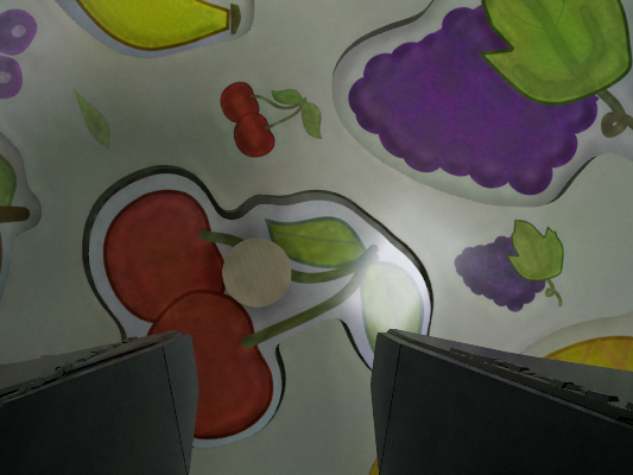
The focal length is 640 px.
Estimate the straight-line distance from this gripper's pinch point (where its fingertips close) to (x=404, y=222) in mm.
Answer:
52

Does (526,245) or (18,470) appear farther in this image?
(526,245)

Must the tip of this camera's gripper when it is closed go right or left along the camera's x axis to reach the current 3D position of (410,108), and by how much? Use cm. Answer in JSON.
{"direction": "right", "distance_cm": 2.5}

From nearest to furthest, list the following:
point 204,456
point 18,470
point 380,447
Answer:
1. point 18,470
2. point 380,447
3. point 204,456

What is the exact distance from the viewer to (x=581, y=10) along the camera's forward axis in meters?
0.139

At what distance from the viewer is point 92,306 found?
0.127 meters

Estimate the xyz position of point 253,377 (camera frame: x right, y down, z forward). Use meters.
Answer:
(-0.013, 0.028, 0.126)

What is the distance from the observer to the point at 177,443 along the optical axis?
0.247 feet

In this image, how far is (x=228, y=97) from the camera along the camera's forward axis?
0.132 metres

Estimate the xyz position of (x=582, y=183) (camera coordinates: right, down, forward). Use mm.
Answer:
(54, -11, 132)

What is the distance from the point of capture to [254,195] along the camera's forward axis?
13.0 cm

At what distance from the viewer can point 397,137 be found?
0.445 feet

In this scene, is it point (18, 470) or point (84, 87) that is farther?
point (84, 87)

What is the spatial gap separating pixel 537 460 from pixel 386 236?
0.099 meters

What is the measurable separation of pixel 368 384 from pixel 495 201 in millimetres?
46

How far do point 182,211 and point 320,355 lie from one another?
0.040m

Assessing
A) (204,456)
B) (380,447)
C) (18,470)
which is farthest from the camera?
(204,456)

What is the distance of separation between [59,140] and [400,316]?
0.079 m

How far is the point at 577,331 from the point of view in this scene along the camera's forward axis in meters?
0.133

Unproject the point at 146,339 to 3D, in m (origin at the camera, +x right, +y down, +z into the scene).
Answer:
(-0.019, 0.011, 0.070)

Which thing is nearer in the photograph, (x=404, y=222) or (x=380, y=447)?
(x=380, y=447)

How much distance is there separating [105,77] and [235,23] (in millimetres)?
30

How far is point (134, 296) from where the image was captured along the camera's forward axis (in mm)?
127

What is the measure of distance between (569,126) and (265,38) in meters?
0.067

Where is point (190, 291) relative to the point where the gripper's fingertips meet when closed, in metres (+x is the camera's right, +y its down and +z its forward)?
(-0.021, 0.000, 0.042)

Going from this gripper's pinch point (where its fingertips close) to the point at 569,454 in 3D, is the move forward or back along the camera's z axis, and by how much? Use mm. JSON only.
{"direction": "back", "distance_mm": 54}

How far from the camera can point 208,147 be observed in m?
0.131
